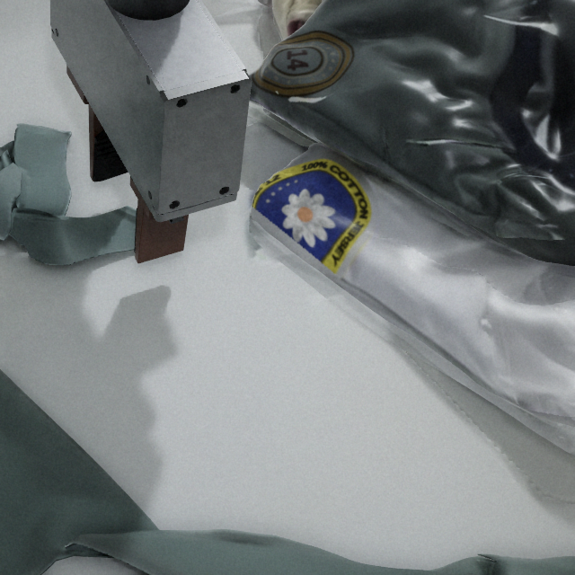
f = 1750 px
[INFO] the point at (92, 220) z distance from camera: 96.6 centimetres
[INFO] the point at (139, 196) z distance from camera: 87.6 centimetres
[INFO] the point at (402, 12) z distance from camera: 100.2 centimetres
